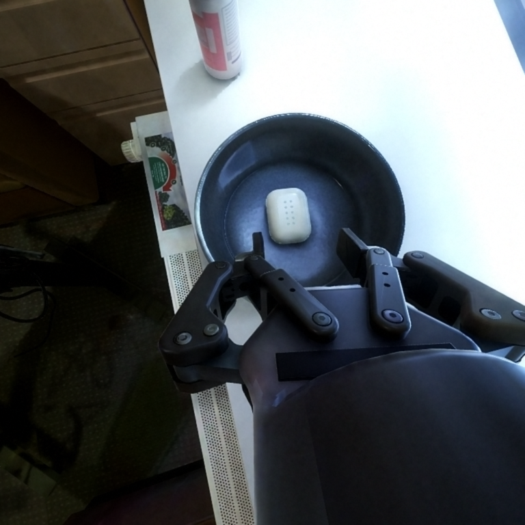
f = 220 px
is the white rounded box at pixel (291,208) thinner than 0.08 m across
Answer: yes
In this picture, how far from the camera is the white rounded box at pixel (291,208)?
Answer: 0.227 m
